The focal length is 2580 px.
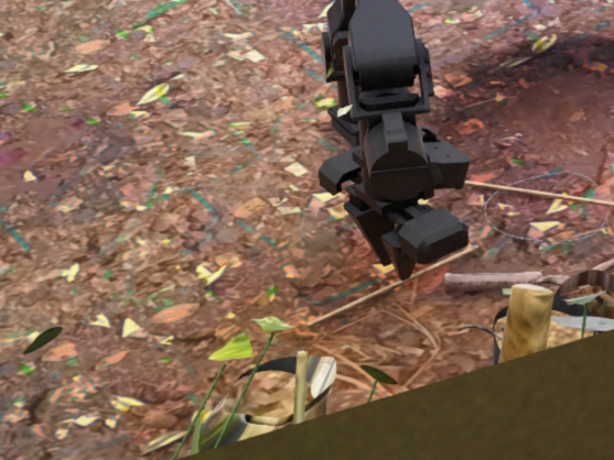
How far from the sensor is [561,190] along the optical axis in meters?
2.755

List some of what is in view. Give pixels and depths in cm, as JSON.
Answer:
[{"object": "thin upright stick", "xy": [299, 394], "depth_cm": 198.2}, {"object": "thin wooden stick", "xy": [356, 304], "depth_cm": 261.6}]

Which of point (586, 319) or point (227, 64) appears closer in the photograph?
point (586, 319)

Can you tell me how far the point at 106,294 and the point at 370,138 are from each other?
38.0 cm

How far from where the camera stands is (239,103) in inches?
116.70

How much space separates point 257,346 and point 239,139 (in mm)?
389

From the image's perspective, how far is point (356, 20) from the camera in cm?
247.5

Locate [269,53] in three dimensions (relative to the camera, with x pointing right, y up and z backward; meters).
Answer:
(-0.044, 0.209, -3.052)

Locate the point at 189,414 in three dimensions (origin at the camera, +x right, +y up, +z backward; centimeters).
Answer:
(-11.5, -17.9, -250.9)

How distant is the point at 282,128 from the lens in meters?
2.912

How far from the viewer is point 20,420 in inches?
99.76

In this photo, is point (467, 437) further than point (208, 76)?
No

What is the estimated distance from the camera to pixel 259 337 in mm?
2592

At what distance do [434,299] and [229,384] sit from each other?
0.236 metres

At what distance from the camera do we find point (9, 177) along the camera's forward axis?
2886 mm

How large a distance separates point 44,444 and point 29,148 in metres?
0.528

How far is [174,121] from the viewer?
2946 millimetres

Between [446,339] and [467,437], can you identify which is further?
[446,339]
